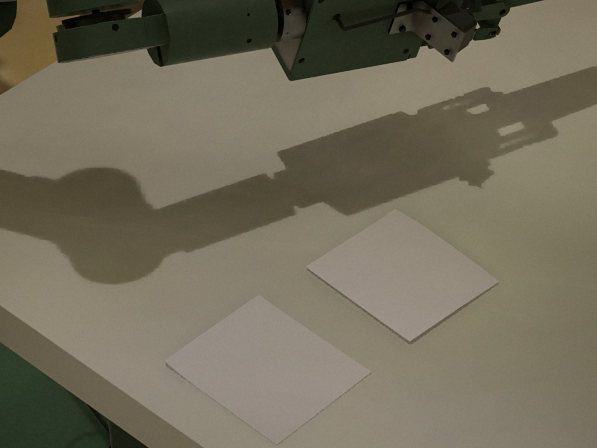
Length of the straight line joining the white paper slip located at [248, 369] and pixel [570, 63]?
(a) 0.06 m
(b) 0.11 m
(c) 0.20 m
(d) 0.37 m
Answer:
d
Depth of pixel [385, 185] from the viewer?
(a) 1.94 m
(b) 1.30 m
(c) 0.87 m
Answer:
b
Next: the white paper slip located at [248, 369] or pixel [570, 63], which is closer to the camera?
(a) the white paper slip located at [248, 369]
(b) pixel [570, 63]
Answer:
a
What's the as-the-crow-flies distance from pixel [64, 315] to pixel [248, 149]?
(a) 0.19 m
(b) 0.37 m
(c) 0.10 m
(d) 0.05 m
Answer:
a
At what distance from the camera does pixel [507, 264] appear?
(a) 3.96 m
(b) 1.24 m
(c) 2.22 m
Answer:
b
